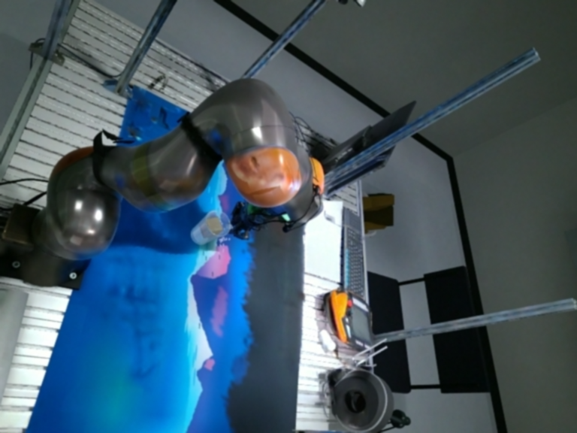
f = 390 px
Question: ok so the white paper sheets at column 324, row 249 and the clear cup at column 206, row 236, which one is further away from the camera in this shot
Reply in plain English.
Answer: That's the white paper sheets.

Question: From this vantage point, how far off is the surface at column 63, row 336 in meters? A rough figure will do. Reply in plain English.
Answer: I'd say 1.0 metres.

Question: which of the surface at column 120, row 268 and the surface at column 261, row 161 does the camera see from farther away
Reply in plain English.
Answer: The surface at column 120, row 268 lies farther out.

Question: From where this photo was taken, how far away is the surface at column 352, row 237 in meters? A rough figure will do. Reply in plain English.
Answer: Estimated at 1.9 metres.

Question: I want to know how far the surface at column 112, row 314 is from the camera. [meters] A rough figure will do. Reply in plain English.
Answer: The camera is 1.1 metres from the surface at column 112, row 314.

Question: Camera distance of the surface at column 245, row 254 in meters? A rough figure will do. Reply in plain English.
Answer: The depth is 1.5 metres.

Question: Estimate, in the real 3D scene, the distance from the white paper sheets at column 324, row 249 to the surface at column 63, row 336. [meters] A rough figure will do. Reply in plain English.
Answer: Approximately 1.1 metres.

